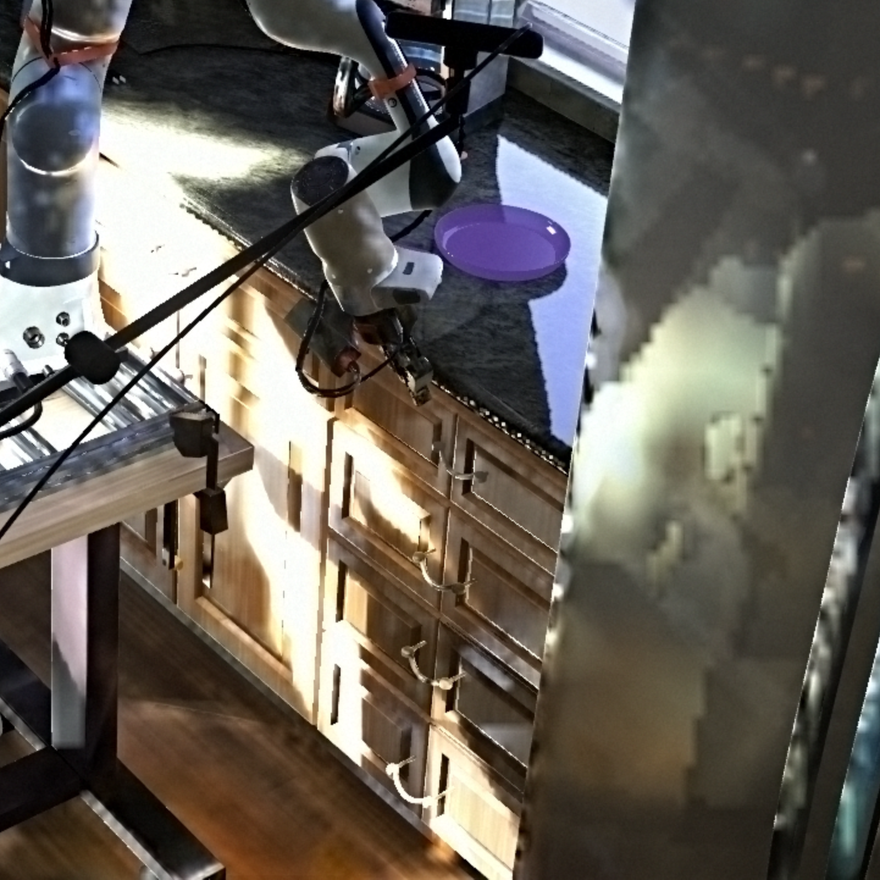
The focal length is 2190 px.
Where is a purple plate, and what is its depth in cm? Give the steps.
Position in the image: (510, 238)
Edges: (436, 242), (570, 242)
Size in the image = 570 - 436 = 134 px
Physical size: about 18.3 cm
Distance = focal length * physical size / size in the image = 2190 * 18.3 / 134 = 299.1 cm
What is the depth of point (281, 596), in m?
3.218
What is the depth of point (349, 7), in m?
2.488
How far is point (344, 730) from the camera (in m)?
3.210
